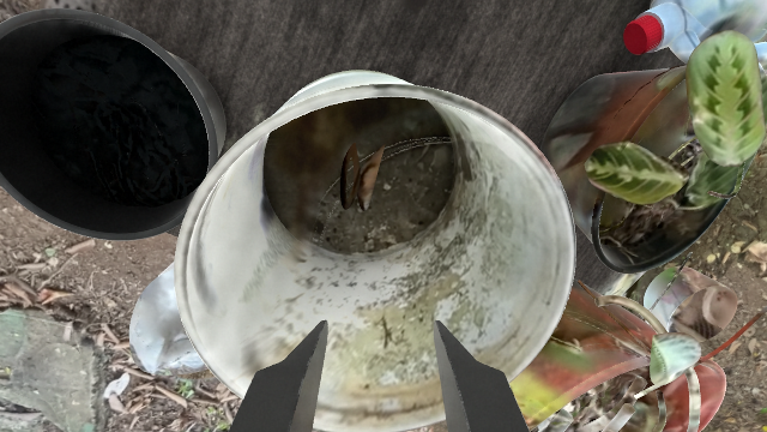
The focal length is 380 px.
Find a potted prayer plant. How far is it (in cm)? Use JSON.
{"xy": [615, 168], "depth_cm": 27.3}
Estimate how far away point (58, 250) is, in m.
1.081
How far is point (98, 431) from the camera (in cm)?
130.6
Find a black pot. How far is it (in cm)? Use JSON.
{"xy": [22, 43], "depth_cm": 22.5}
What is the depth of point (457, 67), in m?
0.332
